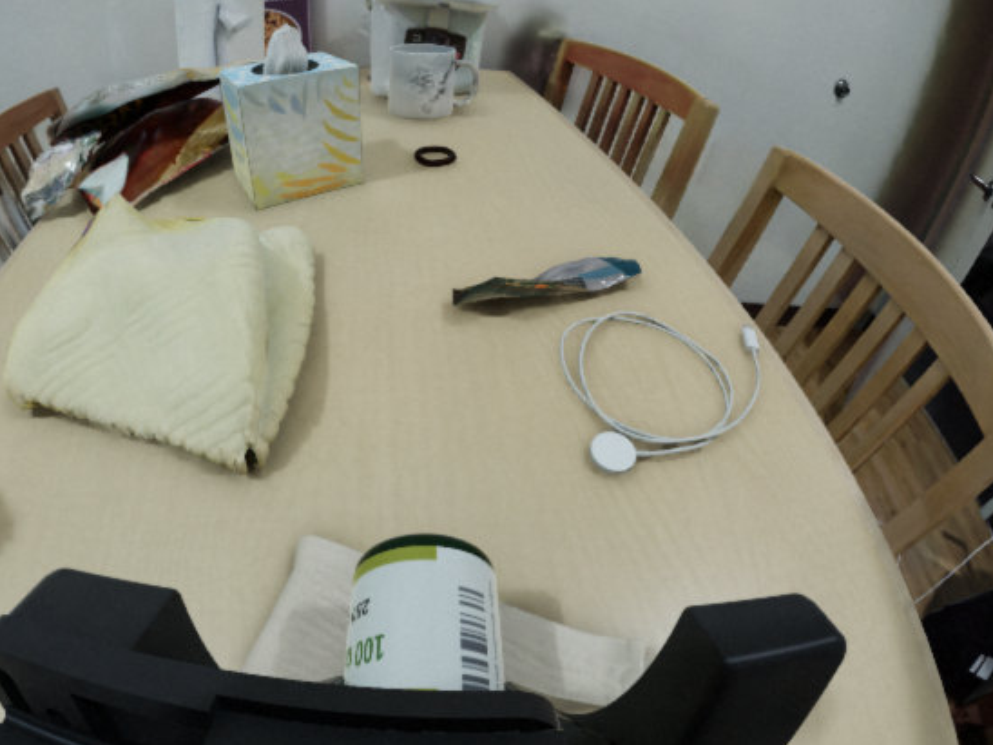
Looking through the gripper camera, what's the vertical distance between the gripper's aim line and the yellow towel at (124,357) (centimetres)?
Up: 7.5 centimetres.
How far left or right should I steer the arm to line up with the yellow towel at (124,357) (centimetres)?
Left: 18.3 centimetres.
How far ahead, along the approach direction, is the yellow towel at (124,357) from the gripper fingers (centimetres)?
15.4 centimetres.
